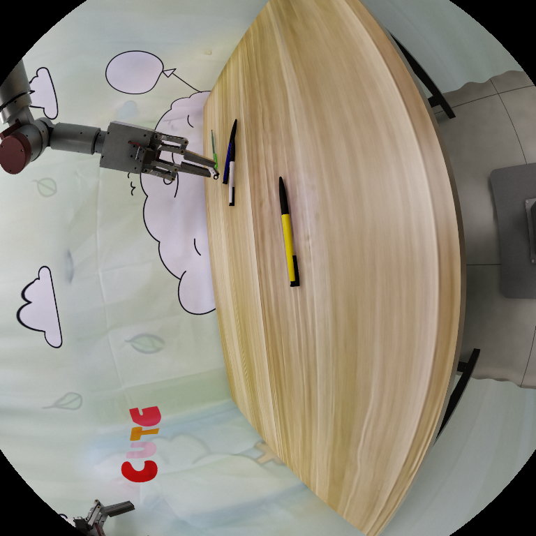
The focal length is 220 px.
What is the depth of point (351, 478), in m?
0.197
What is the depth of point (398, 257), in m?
0.154
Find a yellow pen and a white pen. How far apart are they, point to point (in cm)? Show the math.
Yellow pen: at (284, 203), depth ≈ 26.8 cm
White pen: at (232, 146), depth ≈ 39.1 cm
Difference across the image ≈ 18.3 cm
Depth difference = 39.1 − 26.8 = 12.3 cm
Straight-line distance = √(difference across the image² + depth difference²) = √(18.3² + 12.3²) = 22.0 cm
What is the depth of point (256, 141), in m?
0.324
